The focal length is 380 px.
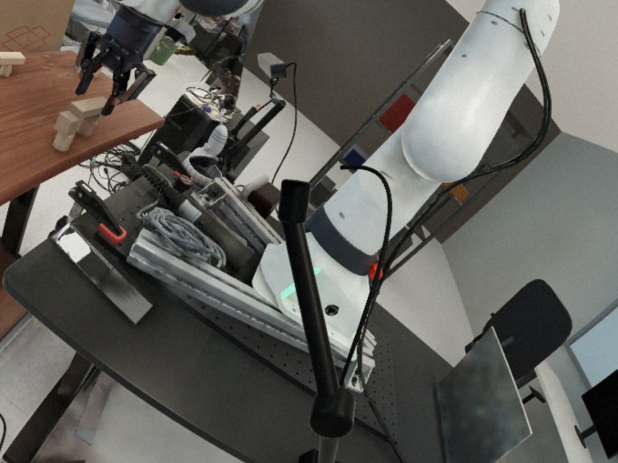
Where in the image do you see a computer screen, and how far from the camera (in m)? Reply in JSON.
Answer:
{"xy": [481, 379], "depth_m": 0.727}

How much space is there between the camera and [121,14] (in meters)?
0.440

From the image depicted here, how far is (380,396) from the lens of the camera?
2.200 ft

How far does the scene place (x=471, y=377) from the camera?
2.515ft

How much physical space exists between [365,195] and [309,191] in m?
0.224

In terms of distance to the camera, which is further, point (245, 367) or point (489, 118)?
point (245, 367)

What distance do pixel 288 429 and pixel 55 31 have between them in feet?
3.250

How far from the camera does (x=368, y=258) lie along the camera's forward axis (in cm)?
57.1

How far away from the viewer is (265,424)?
1.511ft

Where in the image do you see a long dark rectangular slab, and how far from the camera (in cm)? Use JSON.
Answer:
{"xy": [116, 286], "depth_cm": 44.1}

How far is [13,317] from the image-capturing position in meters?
0.873

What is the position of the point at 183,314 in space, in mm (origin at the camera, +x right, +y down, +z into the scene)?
(-175, 114, 506)

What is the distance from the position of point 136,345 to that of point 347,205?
0.339 meters

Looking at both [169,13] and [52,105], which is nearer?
[169,13]

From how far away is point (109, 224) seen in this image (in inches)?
19.24

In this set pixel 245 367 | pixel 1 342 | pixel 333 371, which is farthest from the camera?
pixel 1 342

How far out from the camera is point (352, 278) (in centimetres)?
57.9

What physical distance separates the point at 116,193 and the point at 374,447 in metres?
0.612

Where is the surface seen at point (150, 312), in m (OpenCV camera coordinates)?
(-0.208, 0.105, 0.467)
